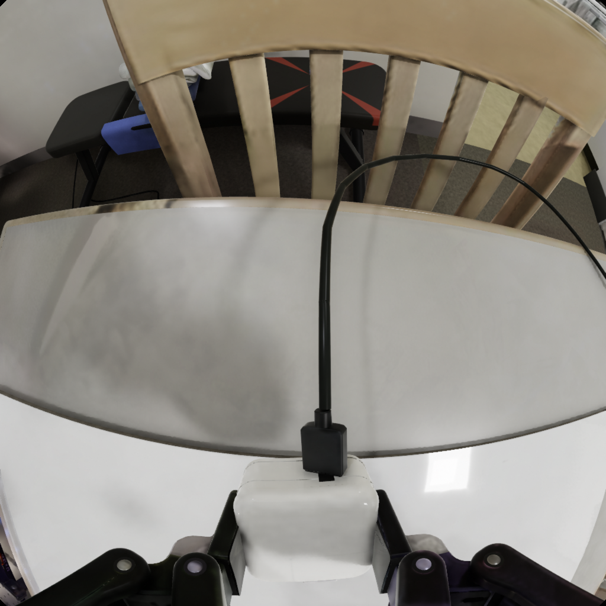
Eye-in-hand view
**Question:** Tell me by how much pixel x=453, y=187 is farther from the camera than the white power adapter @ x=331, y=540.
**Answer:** 0.949 m

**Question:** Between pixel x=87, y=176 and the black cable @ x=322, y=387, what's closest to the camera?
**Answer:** The black cable @ x=322, y=387

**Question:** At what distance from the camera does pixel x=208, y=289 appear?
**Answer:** 0.170 m

